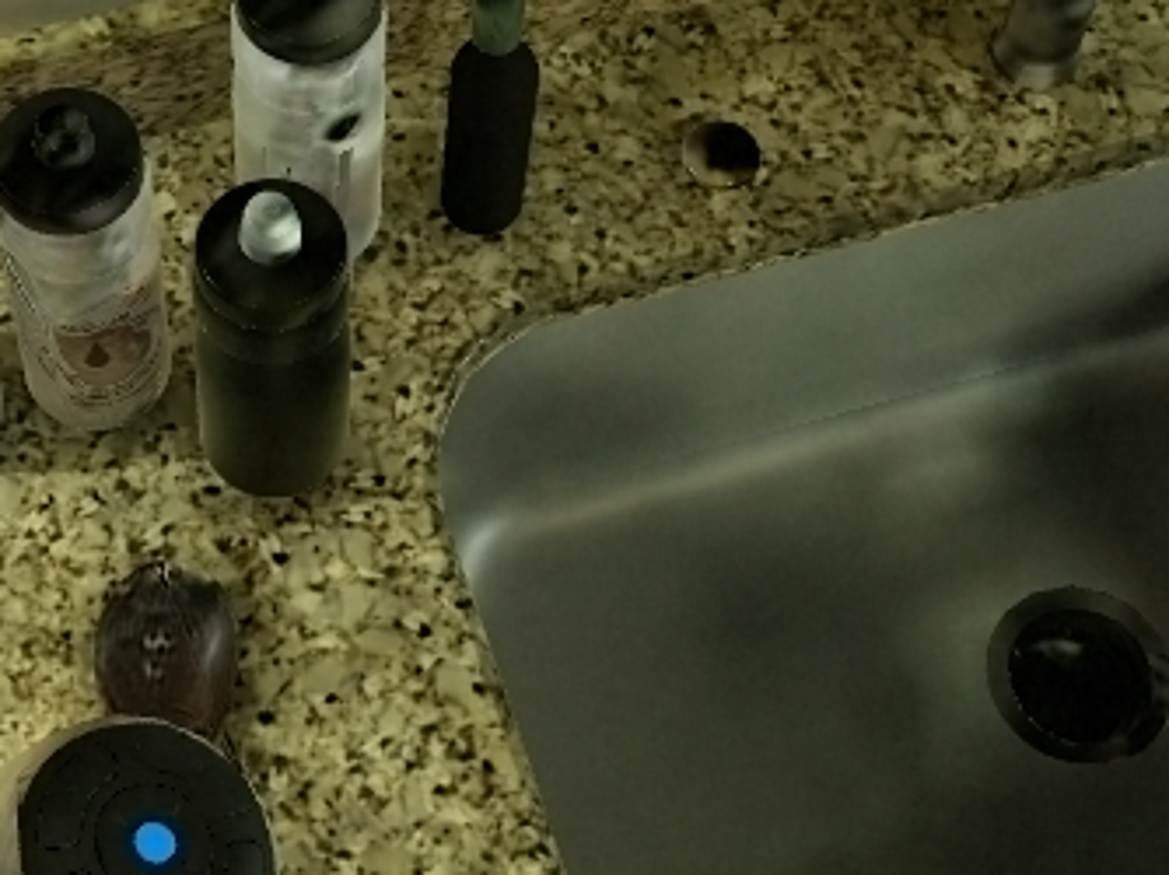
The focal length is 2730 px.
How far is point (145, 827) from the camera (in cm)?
68.7
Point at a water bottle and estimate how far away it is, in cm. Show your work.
Location: (313, 124)
Endpoints: (234, 89), (384, 93)
Span in pixels = sqrt((384 - 234)^2 + (93 - 89)^2) = 150 px
True span: about 7.0 cm
Depth = focal length * true span / span in pixels = 2730 * 7.0 / 150 = 127.4 cm
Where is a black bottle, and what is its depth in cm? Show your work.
Location: (271, 411)
Endpoints: (196, 385), (349, 378)
Span in pixels = sqrt((349 - 196)^2 + (385 - 378)^2) = 153 px
True span: about 7.0 cm
Depth = focal length * true span / span in pixels = 2730 * 7.0 / 153 = 124.9 cm
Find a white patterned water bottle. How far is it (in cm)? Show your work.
Location: (85, 327)
Endpoints: (10, 313), (164, 292)
Span in pixels = sqrt((164 - 10)^2 + (313 - 292)^2) = 155 px
True span: about 7.1 cm
Depth = focal length * true span / span in pixels = 2730 * 7.1 / 155 = 125.1 cm
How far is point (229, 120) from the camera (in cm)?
143.8
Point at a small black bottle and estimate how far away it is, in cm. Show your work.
Location: (502, 96)
Endpoints: (448, 85), (538, 93)
Span in pixels = sqrt((538 - 448)^2 + (93 - 85)^2) = 90 px
True span: about 4.3 cm
Depth = focal length * true span / span in pixels = 2730 * 4.3 / 90 = 130.4 cm
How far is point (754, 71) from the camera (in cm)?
145.2
